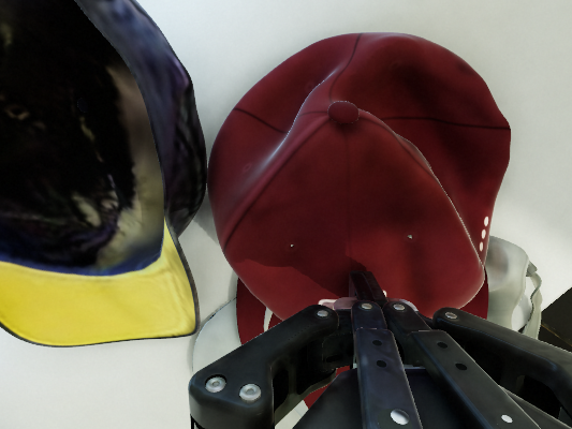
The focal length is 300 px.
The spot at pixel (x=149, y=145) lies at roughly 22.1 centimeters from the camera.
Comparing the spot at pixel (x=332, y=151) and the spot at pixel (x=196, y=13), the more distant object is the spot at pixel (x=196, y=13).
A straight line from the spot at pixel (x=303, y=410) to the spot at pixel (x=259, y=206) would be 19.2 centimeters long.
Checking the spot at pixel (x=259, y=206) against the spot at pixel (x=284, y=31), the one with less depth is the spot at pixel (x=259, y=206).
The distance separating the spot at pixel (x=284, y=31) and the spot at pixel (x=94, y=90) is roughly 13.7 centimeters.
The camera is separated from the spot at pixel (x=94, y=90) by 21.0 centimeters.
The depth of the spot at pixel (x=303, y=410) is 24.1 centimeters.
